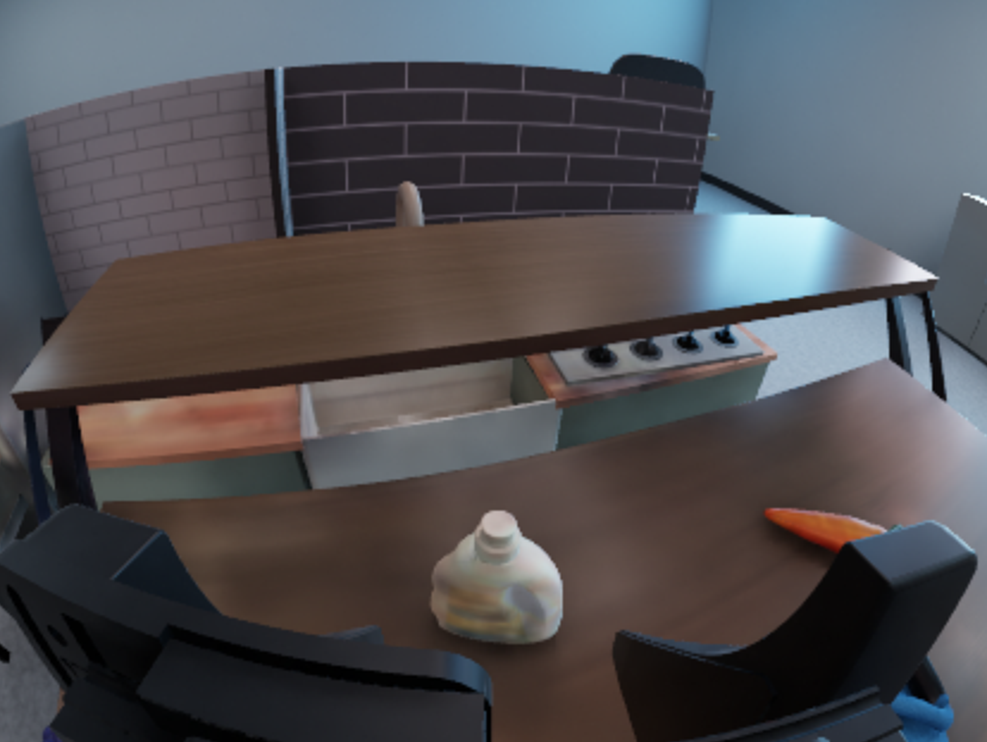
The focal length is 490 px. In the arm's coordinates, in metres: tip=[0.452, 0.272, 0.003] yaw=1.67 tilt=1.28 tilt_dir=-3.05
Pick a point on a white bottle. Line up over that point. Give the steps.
White bottle: pixel (485, 592)
Where the gripper would land: (490, 716)
Gap right in the picture ≈ -0.005 m
Gap up in the picture ≈ 0.042 m
Picture right, in the arm's axes = (cos(yaw), sin(yaw)) = (cos(1.67), sin(1.67)) = (-0.099, 0.995)
Picture up, in the arm's axes = (-sin(yaw), cos(yaw)) = (-0.995, -0.099)
Move = gap right × picture right + gap up × picture up = -0.005 × (-0.099, 0.995) + 0.042 × (-0.995, -0.099) = (-0.041, -0.009) m
New position = tip + move = (0.452, 0.272) + (-0.041, -0.009) = (0.411, 0.263) m
Length of the move = √((-0.041)² + (-0.009)²) = 0.042 m
Lined up already (within 0.02 m)? 0.042 ≥ 0.02, so no
